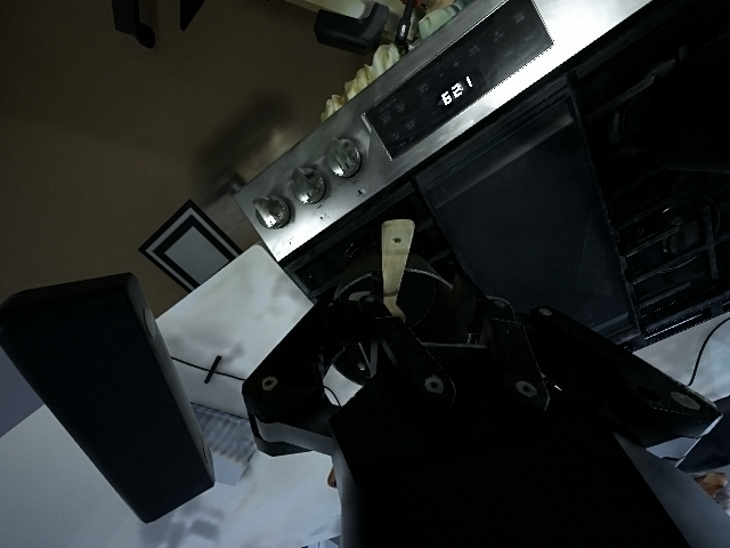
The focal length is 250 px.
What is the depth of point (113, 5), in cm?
87.8
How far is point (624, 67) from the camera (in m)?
0.358
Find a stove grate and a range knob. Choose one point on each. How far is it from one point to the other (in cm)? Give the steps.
Stove grate: pixel (707, 249), depth ~ 41.4 cm
Range knob: pixel (273, 219), depth ~ 37.5 cm
Offset across the image ~ 71.7 cm
Depth offset = 41.4 - 37.5 = 3.9 cm
Distance = sqrt(offset across the image**2 + depth offset**2) = sqrt(71.7**2 + 3.9**2) = 71.8 cm
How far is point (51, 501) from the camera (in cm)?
71.8
